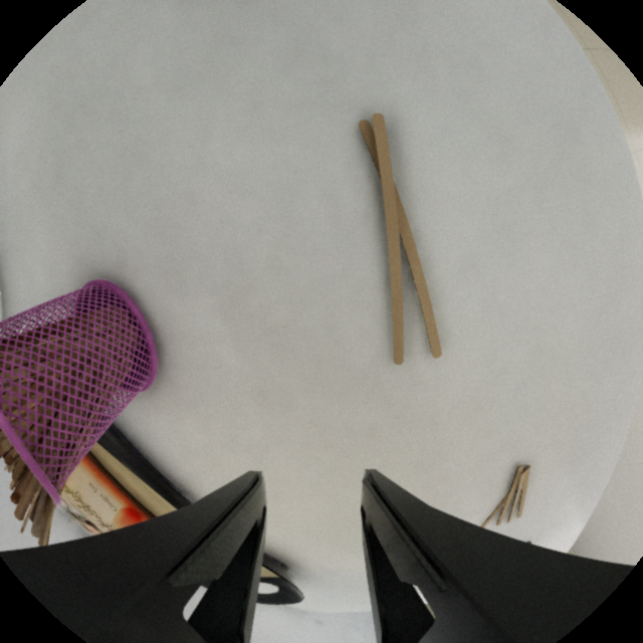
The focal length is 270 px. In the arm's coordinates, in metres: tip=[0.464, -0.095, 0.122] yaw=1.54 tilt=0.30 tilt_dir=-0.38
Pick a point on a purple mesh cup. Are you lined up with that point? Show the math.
Purple mesh cup: pixel (106, 289)
Where the gripper would land: (331, 381)
Offset right in the picture ≈ -0.131 m
Offset up in the picture ≈ 0.048 m
Picture right, in the arm's axes = (cos(yaw), sin(yaw)) = (cos(1.54), sin(1.54)) = (0.031, 1.000)
Picture up, in the arm's axes = (-sin(yaw), cos(yaw)) = (-1.000, 0.031)
Move = offset right * picture right + offset up * picture up = -0.131 * (0.031, 1.000) + 0.048 * (-1.000, 0.031) = (-0.052, -0.130) m
New position = tip + move = (0.464, -0.095) + (-0.052, -0.130) = (0.412, -0.225) m
Length of the move = sqrt((-0.052)^2 + (-0.130)^2) = 0.140 m
Lined up (within 0.02 m)? 0.140 >= 0.02, so no
